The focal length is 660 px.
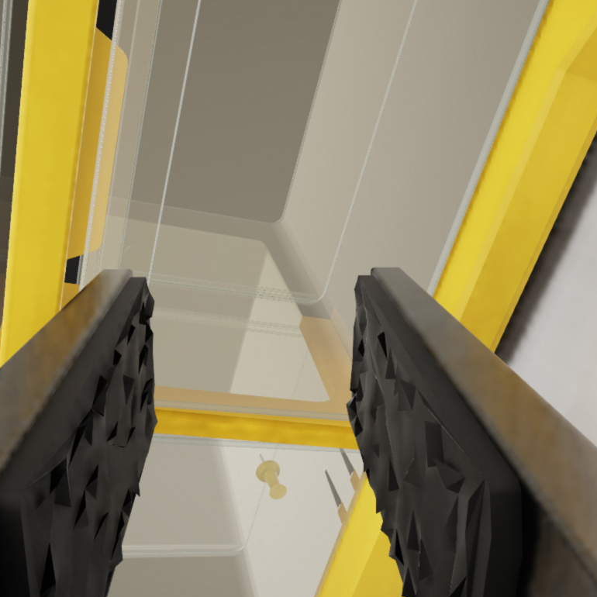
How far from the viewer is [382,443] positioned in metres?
0.071

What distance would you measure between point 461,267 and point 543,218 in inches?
0.78

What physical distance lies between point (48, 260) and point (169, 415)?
48 millimetres

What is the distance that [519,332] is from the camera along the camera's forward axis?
16.5 cm

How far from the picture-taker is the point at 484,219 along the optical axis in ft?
0.475

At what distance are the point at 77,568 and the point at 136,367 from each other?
1.17 inches

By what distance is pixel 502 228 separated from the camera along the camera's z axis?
5.59 inches

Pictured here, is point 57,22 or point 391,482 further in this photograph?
point 57,22

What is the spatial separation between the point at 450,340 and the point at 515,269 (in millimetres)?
92

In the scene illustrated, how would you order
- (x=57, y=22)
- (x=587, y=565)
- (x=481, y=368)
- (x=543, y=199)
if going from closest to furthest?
(x=587, y=565) → (x=481, y=368) → (x=57, y=22) → (x=543, y=199)

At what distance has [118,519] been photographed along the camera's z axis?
0.066 meters

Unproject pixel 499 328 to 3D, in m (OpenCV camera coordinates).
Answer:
(0.047, 0.007, 0.155)

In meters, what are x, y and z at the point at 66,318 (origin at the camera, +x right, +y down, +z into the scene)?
(-0.024, 0.002, 0.067)

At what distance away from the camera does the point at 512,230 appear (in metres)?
0.143

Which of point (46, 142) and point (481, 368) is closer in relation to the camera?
point (481, 368)

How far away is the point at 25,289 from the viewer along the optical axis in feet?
0.419

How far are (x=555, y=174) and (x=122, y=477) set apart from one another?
0.110 metres

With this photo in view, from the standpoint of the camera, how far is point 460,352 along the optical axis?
2.35 inches

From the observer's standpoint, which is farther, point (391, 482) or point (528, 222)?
point (528, 222)

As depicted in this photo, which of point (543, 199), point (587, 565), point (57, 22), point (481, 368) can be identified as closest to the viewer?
point (587, 565)

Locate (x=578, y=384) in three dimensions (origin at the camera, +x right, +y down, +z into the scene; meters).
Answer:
(0.060, 0.018, 0.144)

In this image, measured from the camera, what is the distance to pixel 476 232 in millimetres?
147
